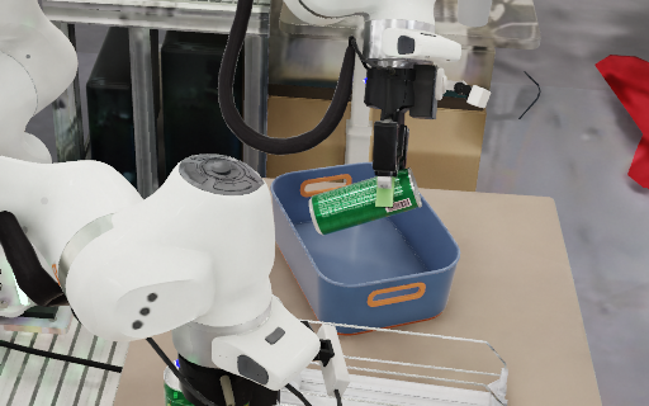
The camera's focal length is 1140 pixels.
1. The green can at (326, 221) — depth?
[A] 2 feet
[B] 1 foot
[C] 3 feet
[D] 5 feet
D
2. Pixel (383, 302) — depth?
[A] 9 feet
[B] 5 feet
B
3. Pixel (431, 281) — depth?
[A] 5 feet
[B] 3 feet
A
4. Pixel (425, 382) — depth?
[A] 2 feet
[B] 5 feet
B
